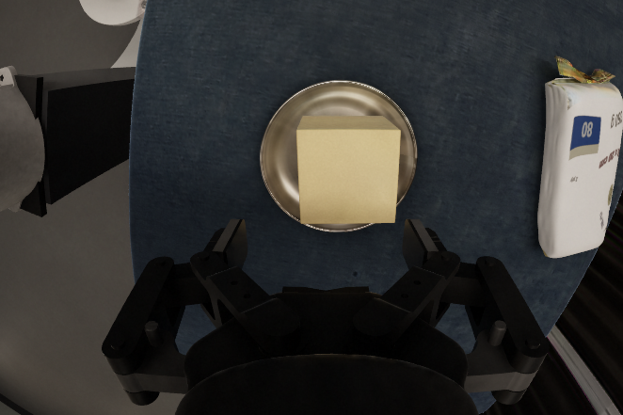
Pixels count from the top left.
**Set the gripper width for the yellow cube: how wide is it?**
69 millimetres

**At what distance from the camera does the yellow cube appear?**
227 millimetres

